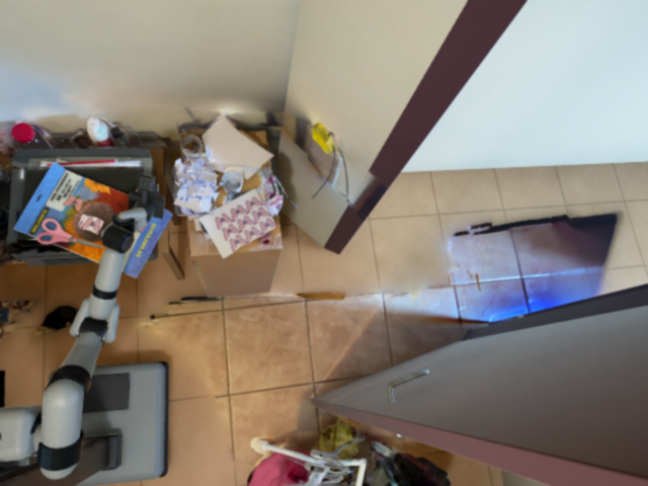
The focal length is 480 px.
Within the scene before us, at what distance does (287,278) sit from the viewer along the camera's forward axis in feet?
8.185

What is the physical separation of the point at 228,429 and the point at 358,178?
1.353 metres

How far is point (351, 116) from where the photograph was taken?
146.8 centimetres

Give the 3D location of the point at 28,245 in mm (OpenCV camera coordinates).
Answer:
(-893, 8, 1446)

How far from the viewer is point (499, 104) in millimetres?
2157

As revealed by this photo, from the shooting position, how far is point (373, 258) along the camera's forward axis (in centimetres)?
260.2

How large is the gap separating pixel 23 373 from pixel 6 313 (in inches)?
39.35

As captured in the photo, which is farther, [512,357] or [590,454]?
[512,357]

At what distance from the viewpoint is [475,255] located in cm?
270.5

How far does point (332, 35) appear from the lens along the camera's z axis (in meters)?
1.247

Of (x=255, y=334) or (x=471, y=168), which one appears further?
(x=471, y=168)

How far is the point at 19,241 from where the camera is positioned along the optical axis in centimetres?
143.6

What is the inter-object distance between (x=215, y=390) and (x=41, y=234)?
46.29 inches

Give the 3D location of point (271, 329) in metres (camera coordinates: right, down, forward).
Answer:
(-0.263, 0.436, 2.410)

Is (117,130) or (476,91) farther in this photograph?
(476,91)

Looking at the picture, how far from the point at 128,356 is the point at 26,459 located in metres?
1.119

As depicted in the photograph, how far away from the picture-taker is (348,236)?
2.274 meters
